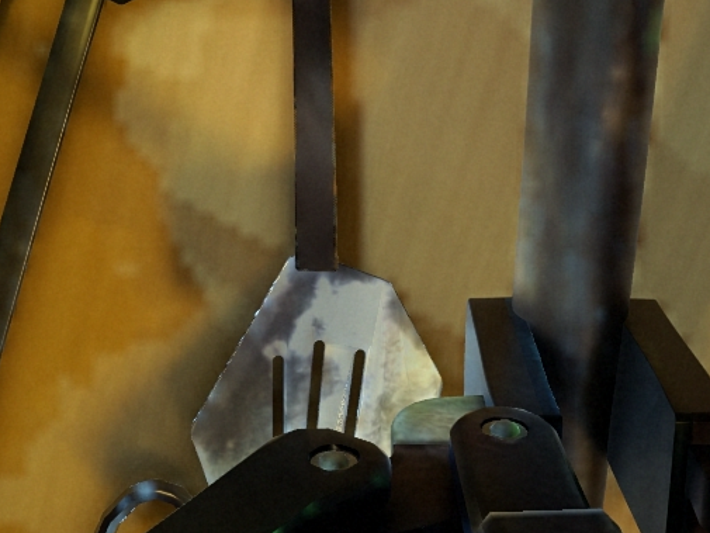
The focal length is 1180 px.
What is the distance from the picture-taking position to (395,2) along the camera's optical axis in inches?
10.07

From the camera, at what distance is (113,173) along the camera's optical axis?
0.886 feet

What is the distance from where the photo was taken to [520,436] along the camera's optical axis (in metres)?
0.123

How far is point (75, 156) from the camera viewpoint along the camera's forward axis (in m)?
0.269

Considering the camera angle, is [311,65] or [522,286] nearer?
[522,286]

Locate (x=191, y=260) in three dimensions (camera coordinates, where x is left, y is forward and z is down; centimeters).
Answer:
(3.9, 27.8, -0.1)

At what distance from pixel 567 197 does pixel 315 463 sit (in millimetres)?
50

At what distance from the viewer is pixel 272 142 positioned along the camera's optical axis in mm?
267

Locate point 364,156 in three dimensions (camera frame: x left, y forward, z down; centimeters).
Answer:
(-0.2, 26.8, -2.5)

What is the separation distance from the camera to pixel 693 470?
0.131m

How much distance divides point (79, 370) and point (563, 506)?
7.83 inches

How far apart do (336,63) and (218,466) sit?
3.91 inches

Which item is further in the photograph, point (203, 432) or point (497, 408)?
point (203, 432)

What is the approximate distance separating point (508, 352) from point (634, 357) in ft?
0.055

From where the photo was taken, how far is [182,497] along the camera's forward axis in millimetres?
290

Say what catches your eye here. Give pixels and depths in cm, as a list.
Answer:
- slotted spatula [315,291]: 27.7 cm

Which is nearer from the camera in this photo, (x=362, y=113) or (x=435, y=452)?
(x=435, y=452)

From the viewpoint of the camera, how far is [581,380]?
0.514 feet
